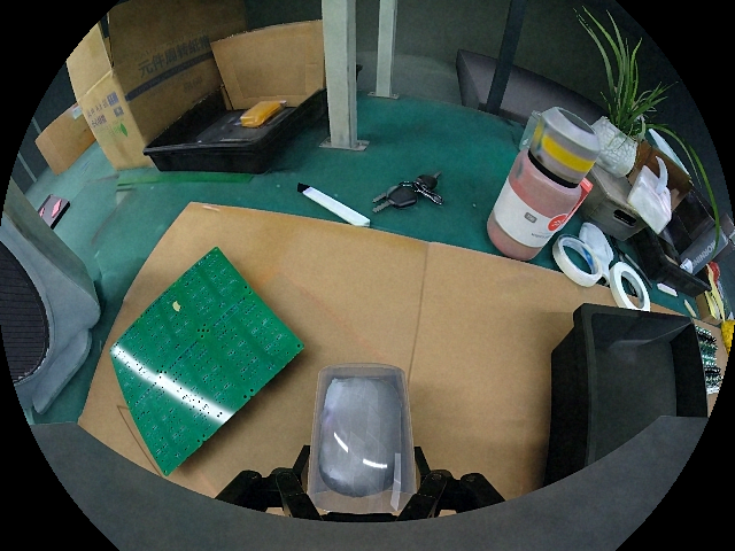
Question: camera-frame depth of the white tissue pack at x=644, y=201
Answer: About 9.9 inches.

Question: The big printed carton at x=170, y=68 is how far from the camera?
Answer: It's about 13.4 inches away.

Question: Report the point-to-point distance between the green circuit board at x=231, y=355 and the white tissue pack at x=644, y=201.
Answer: Approximately 26.4 inches.

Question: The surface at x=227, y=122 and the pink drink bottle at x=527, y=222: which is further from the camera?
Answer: The surface at x=227, y=122 is deeper.

